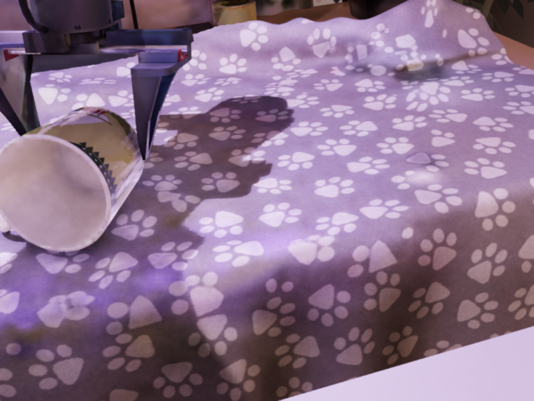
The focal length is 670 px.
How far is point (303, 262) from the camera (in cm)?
48.3
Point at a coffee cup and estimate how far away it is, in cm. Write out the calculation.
Pixel: (51, 163)
Opposite edges: (71, 110), (71, 251)
Size in the image = 251 - 110 = 141 px
True size ≈ 10.4 cm
Depth = focal length * true size / size in the image = 670 * 10.4 / 141 = 49.4 cm
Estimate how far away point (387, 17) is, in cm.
80.1
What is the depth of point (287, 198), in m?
0.530
